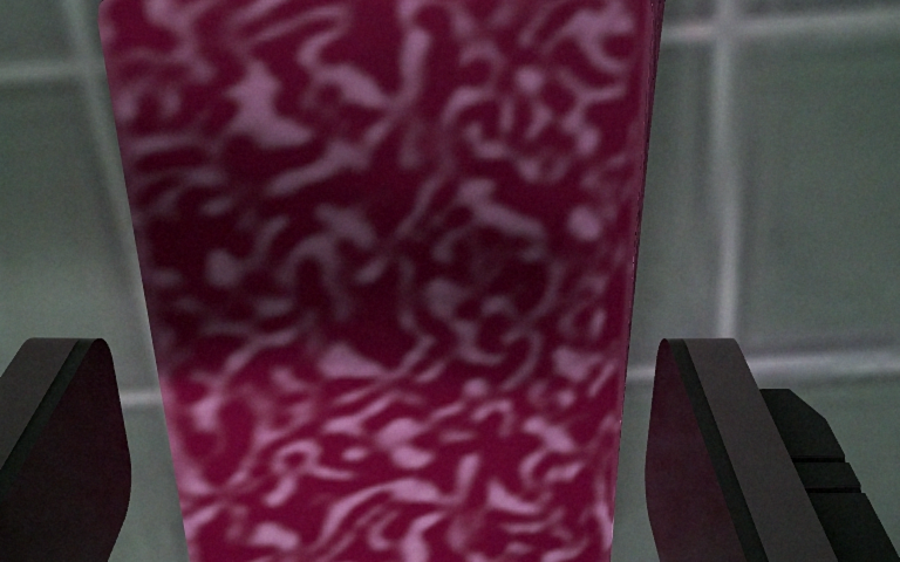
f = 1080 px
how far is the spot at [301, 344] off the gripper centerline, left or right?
0.011 meters left
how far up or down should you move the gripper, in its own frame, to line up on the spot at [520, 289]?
0.005 meters up
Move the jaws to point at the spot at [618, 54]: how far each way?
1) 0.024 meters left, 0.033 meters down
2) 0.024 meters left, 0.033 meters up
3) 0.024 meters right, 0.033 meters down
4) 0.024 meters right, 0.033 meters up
4) 0.024 meters right, 0.033 meters up
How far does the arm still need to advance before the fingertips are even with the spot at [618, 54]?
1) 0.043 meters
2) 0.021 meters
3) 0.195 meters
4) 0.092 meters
2) 0.021 meters
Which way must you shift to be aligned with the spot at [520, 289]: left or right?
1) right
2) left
1) right
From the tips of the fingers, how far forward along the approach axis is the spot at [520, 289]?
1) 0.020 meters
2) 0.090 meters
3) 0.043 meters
1) 0.020 meters
